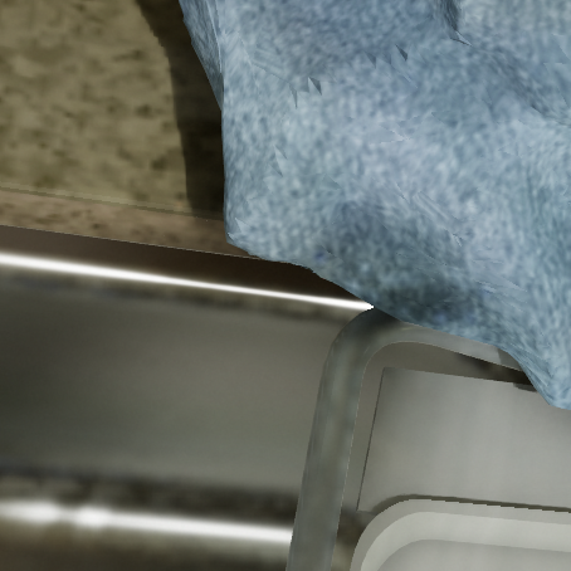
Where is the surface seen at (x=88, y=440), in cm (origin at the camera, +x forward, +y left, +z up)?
(45.5, 5.7, -4.5)

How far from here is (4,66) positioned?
352 mm

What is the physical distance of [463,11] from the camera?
293 millimetres

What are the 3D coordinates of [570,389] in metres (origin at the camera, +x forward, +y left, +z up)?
(0.321, -0.059, -0.021)

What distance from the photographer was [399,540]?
1.049ft

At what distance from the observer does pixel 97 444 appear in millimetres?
457

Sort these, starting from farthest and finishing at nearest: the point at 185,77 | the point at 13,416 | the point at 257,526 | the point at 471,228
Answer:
1. the point at 257,526
2. the point at 13,416
3. the point at 185,77
4. the point at 471,228

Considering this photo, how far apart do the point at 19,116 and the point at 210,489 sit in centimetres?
16.2

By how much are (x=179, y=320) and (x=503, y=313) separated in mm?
102

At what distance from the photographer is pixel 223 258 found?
38.4 cm

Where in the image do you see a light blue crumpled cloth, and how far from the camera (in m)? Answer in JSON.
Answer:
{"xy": [566, 133], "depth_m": 0.309}

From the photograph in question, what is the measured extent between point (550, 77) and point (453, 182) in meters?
0.029

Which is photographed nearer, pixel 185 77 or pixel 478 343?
pixel 478 343

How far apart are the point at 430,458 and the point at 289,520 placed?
15.5 cm

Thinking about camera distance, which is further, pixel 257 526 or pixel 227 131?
pixel 257 526

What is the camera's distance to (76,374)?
41.8cm

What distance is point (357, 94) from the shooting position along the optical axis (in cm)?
30.9

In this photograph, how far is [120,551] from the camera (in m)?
0.468
